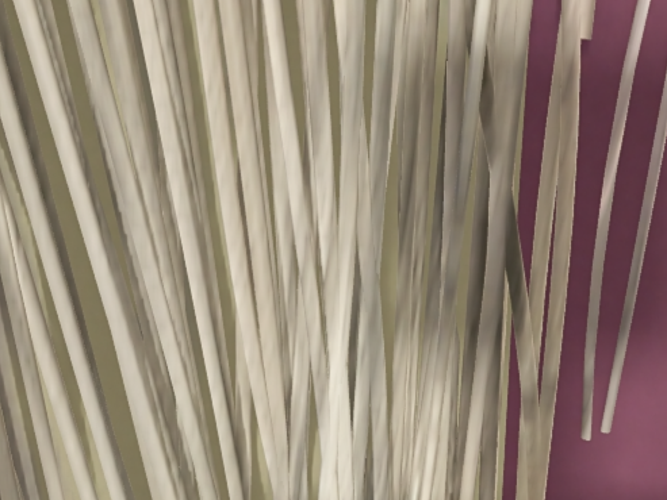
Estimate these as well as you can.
**Question:** How far off is the surface at column 398, row 93 from whoever took this picture?
A. 30 cm
B. 10 cm
C. 17 cm
D. 53 cm
**Answer:** B

**Question:** Quick one: depth of the surface at column 493, row 396?
A. 5 cm
B. 10 cm
**Answer:** B

**Question:** Give an estimate of the distance between the surface at column 18, row 427 and the surface at column 467, row 326.
A. 70 cm
B. 32 cm
C. 7 cm
D. 15 cm
**Answer:** C

**Question:** Estimate how far from the lens the surface at column 508, row 134 is.
A. 9 cm
B. 5 cm
**Answer:** A

**Question:** Please tell me the depth of the surface at column 18, row 427 as seen from the camera.
A. 10 cm
B. 83 cm
C. 42 cm
D. 21 cm
**Answer:** A

**Question:** The surface at column 361, row 215 is how far from the camera?
A. 5 cm
B. 9 cm
C. 19 cm
D. 39 cm
**Answer:** B

**Question:** depth of the surface at column 14, row 437
A. 2 cm
B. 6 cm
C. 10 cm
D. 4 cm
**Answer:** C

**Question:** Give me the depth of the surface at column 467, row 326.
A. 10 cm
B. 5 cm
**Answer:** A

